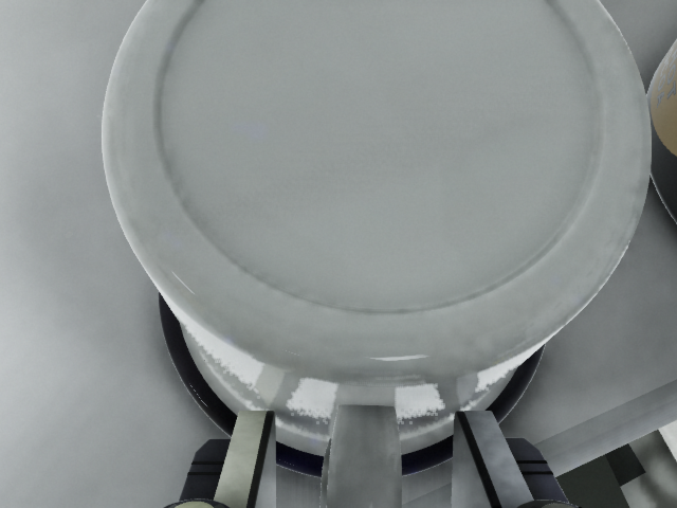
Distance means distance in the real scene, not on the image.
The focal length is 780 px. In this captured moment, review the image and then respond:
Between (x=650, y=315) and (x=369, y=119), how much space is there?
10.8 cm

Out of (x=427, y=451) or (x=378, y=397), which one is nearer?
(x=378, y=397)

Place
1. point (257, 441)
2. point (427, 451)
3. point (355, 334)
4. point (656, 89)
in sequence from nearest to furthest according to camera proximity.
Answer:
point (355, 334) < point (257, 441) < point (427, 451) < point (656, 89)

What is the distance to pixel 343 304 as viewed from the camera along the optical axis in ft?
0.331

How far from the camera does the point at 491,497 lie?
0.112m

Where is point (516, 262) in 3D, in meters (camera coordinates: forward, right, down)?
(0.103, 0.024, 0.001)

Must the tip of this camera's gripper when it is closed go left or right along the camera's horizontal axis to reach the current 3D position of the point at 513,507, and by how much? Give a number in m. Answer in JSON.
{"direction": "right", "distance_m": 0.020}

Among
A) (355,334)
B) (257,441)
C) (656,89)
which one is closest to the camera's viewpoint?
(355,334)

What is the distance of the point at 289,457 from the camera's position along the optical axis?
168 mm

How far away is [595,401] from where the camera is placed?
0.586 ft

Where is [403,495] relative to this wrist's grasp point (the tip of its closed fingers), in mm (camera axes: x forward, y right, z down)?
(23, 9, 15)

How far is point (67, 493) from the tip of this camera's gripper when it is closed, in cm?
6.9

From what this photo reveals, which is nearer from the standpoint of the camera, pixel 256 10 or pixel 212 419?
pixel 256 10

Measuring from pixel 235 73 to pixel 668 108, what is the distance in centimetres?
11.7

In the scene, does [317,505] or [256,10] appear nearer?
[256,10]

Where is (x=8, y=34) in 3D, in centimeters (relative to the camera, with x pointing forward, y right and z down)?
(21.0, -8.9, -5.9)

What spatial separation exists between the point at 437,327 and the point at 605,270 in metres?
0.025

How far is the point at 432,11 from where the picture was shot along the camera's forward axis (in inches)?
4.61

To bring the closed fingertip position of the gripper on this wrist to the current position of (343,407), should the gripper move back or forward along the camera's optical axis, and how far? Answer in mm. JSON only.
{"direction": "back", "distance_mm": 32}

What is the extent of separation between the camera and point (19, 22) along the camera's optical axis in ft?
0.693

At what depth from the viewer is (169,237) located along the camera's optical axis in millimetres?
102

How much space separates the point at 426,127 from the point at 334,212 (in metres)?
0.018

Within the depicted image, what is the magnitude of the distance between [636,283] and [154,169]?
12.9 centimetres

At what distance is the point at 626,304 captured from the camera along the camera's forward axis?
18.7 cm

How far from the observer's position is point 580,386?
180 millimetres

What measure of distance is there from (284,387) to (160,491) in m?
0.071

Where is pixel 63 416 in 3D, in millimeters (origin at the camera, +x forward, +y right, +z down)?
(175, -62, 37)
